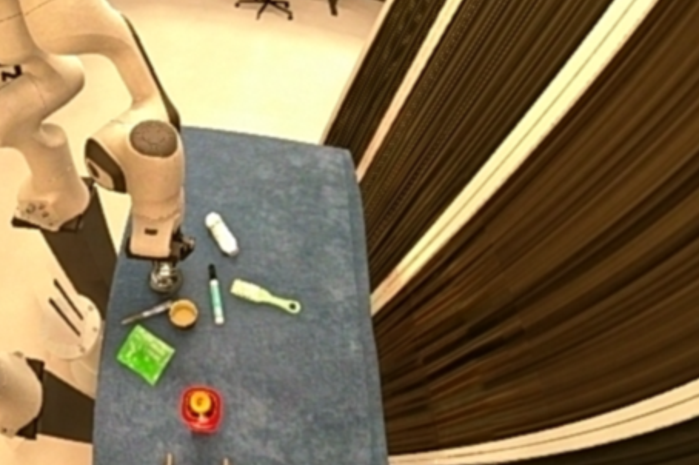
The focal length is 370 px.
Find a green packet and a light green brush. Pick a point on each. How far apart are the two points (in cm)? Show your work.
Green packet: at (137, 344), depth ≈ 68.7 cm
Light green brush: at (245, 291), depth ≈ 80.8 cm
Offset in the image plane ≈ 23.9 cm
Depth offset = 80.8 - 68.7 = 12.1 cm
Straight-line distance = sqrt(offset in the image plane^2 + depth offset^2) = sqrt(23.9^2 + 12.1^2) = 26.8 cm
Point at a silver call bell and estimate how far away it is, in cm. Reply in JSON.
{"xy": [160, 282], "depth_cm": 74.2}
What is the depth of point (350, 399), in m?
0.787
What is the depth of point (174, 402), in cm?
66.2
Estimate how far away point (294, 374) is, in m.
0.777
